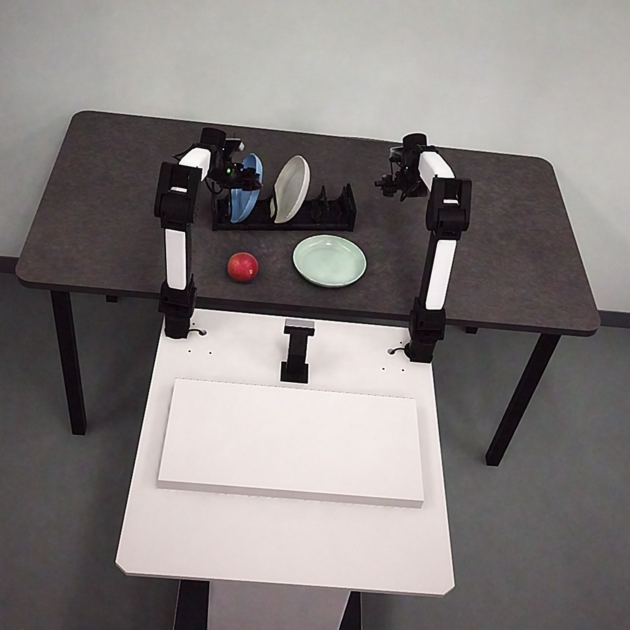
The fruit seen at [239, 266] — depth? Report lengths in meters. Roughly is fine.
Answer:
roughly 2.2 metres
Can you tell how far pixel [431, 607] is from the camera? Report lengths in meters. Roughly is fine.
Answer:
roughly 2.4 metres
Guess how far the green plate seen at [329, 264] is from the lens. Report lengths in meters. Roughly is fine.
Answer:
roughly 2.3 metres
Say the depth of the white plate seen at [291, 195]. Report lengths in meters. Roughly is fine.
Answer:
roughly 2.4 metres
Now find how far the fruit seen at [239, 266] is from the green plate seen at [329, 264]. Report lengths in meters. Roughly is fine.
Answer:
roughly 0.3 metres
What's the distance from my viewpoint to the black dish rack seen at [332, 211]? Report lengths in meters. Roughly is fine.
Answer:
roughly 2.4 metres
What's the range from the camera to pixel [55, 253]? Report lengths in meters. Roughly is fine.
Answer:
roughly 2.2 metres
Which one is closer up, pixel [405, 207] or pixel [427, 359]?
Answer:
pixel [427, 359]
